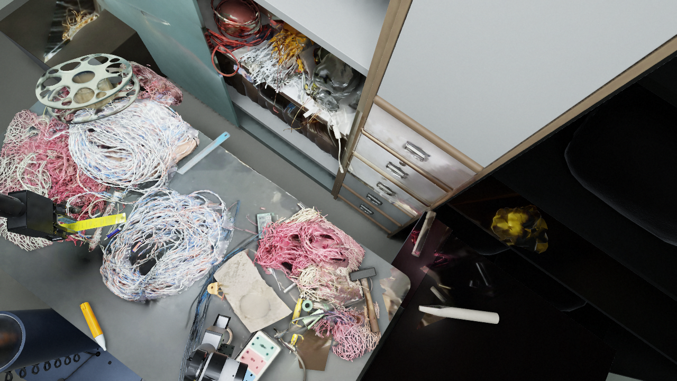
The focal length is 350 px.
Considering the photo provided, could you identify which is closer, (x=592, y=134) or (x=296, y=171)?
(x=592, y=134)

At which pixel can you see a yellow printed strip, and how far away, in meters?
(75, 227), 0.999 meters

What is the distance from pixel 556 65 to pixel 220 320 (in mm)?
947

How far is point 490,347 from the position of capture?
46.26 inches

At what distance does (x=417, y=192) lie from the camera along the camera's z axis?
1279 mm

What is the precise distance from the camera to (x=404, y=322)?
1169 millimetres

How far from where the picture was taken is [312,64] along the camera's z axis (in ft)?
4.578

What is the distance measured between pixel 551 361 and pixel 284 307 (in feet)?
3.005

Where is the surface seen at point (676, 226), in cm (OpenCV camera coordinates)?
(78.5, 8.4, 81.5)

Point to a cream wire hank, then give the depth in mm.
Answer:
(16, 186), 1085 mm

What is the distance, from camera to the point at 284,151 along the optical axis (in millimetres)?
1971

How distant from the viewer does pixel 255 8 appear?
138.3cm

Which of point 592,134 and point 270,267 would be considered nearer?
point 592,134

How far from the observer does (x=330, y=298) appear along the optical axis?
110.1 cm

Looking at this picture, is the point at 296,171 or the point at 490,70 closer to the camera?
the point at 490,70

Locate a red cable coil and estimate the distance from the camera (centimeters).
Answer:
(233, 14), 133.4 centimeters

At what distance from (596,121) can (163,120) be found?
124.1cm

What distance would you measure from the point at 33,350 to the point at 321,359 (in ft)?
2.573

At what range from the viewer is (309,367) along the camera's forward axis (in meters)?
1.050

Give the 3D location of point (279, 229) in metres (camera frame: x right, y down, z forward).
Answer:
(-0.182, 0.120, 1.081)

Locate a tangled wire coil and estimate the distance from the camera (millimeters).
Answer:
(192, 214), 1103 millimeters
